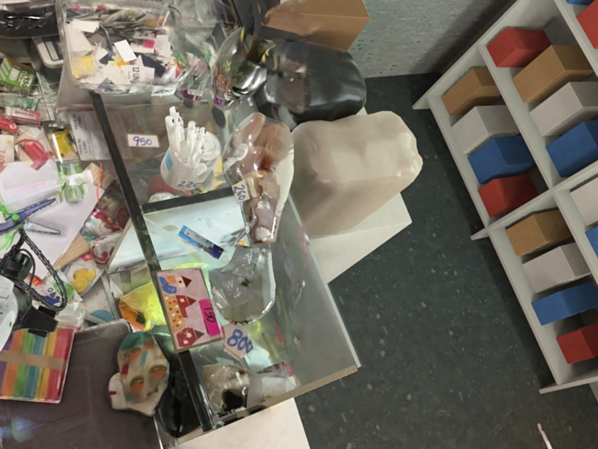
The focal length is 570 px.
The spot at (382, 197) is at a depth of 50.1 inches.
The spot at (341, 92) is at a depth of 47.9 inches.
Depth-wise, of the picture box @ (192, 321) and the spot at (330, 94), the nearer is the picture box @ (192, 321).
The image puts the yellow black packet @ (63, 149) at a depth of 46.6 inches.
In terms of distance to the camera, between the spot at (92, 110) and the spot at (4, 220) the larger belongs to the spot at (92, 110).
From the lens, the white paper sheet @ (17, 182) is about 44.2 inches away.
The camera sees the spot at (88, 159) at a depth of 46.6 inches.
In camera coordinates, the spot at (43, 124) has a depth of 47.1 inches.
